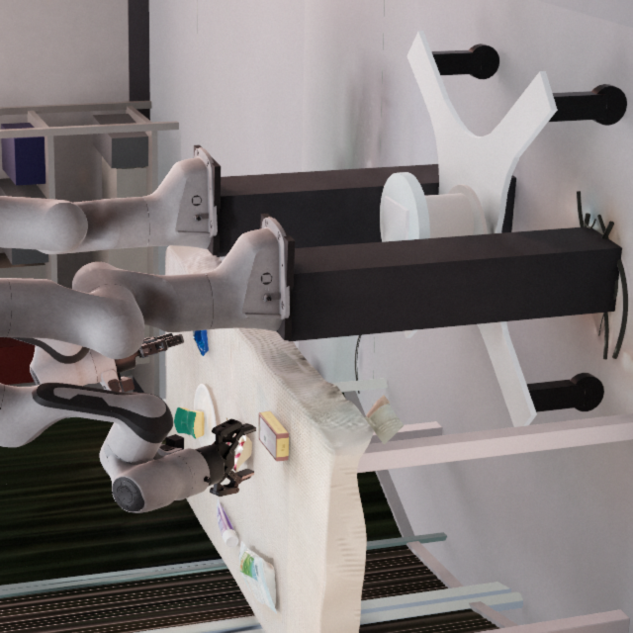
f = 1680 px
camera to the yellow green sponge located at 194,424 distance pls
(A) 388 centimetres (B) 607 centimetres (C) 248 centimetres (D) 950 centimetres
A
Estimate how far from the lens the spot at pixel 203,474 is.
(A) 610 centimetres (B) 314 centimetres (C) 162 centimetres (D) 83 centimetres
B
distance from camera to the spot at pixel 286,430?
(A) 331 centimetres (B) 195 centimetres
A
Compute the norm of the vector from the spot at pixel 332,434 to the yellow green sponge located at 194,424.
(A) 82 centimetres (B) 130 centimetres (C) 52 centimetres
A
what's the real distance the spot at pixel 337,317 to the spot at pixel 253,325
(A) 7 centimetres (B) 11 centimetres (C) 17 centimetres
C
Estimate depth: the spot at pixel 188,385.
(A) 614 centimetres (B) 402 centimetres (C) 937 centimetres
B
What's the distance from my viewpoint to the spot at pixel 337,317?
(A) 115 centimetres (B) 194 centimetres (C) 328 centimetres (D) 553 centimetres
C
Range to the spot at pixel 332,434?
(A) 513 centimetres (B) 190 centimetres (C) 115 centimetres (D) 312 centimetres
D
